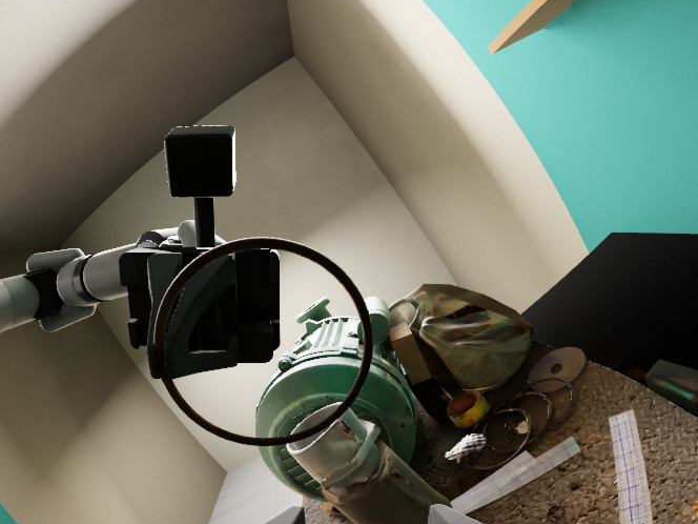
Operator: the depth at the small cardboard box at (398, 335)?
Robot: approximately 49.4cm
Operator: Between the ring at (296, 248) and the spot at (597, 214), which is further from where the shot was taken?
Robot: the spot at (597, 214)
Operator: How far away does the cutting disc at (576, 359) sit from the point where this was shot?
Robot: approximately 41.9cm
